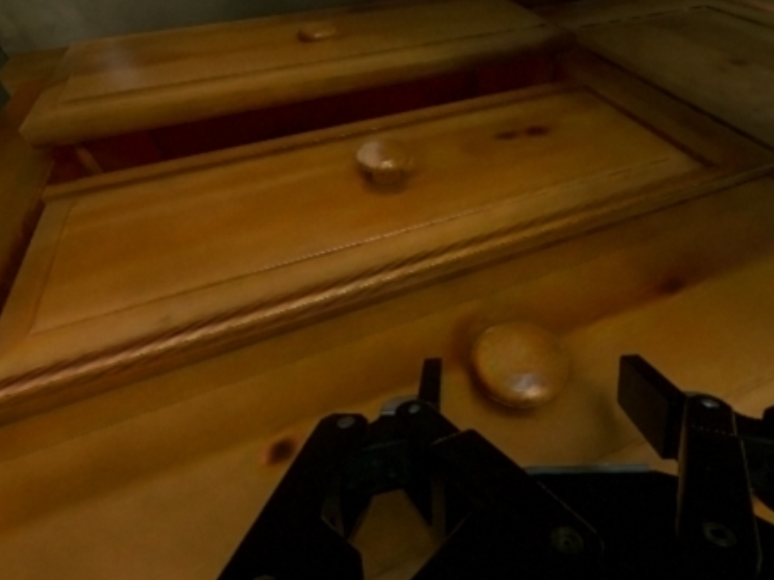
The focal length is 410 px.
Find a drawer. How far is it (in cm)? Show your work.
Position in the image: (228, 220)
Opposite edges: (8, 295), (622, 114)
Apparent size = √((622 − 8)² + (295 − 114)²) = 640 px
Actual size ≈ 51.9 cm
Distance from the camera = focal length × actual size / apparent size = 410 × 51.9 / 640 = 33.2 cm
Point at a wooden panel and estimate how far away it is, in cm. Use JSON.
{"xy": [761, 67], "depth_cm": 49.3}
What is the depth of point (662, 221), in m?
0.275
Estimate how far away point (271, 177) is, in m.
0.347
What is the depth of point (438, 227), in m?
0.303
